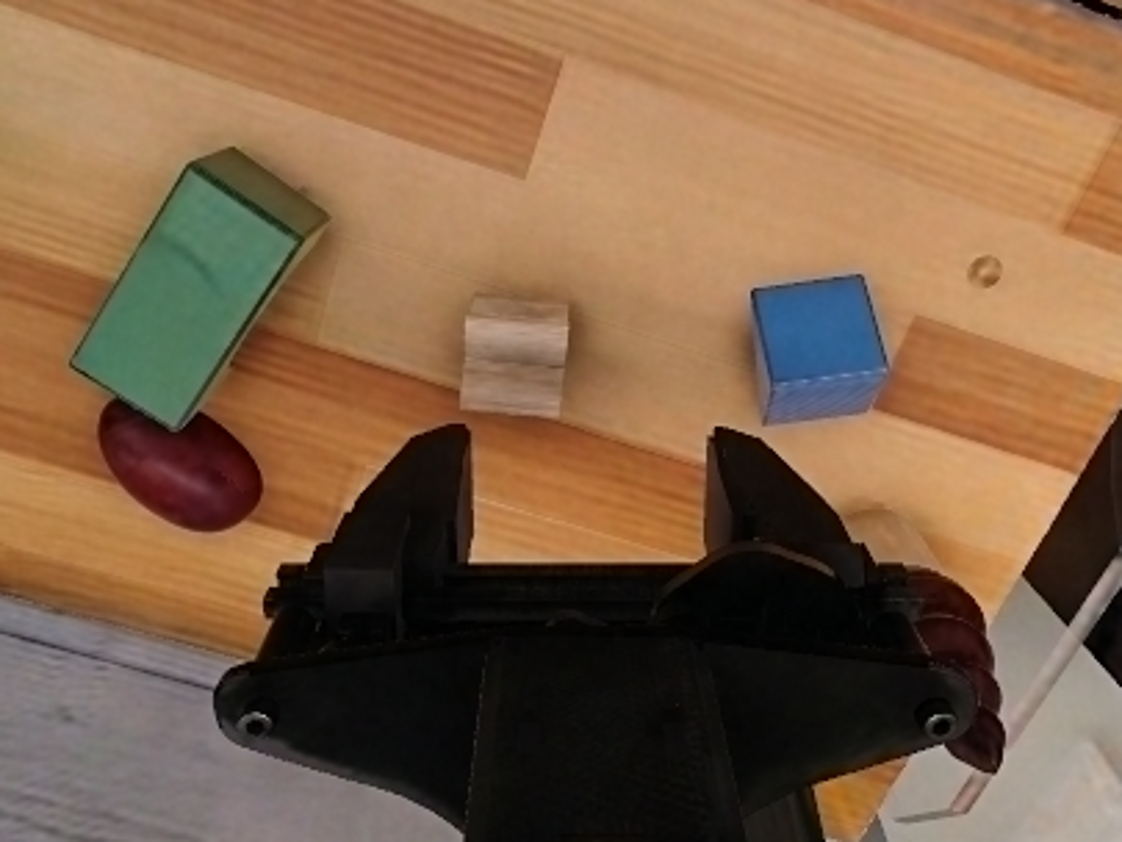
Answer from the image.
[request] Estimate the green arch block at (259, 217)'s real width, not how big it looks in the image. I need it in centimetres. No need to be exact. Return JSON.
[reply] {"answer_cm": 3}
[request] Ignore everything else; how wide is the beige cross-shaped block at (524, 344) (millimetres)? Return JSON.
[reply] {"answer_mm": 25}
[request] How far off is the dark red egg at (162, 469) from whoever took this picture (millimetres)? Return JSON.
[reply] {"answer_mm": 242}
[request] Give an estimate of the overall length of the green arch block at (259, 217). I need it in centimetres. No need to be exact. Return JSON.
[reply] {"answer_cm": 6}
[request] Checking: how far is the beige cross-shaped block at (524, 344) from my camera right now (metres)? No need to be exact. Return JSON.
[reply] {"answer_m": 0.22}
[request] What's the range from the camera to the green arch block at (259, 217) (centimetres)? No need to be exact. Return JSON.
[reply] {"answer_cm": 20}
